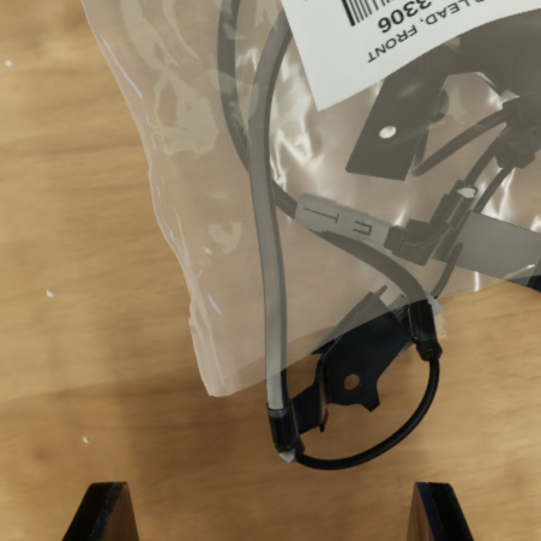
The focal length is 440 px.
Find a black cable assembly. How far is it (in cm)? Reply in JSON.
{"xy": [367, 347], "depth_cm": 17.7}
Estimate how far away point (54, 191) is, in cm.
20.8
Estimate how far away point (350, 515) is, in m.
0.23
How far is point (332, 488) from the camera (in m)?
0.23
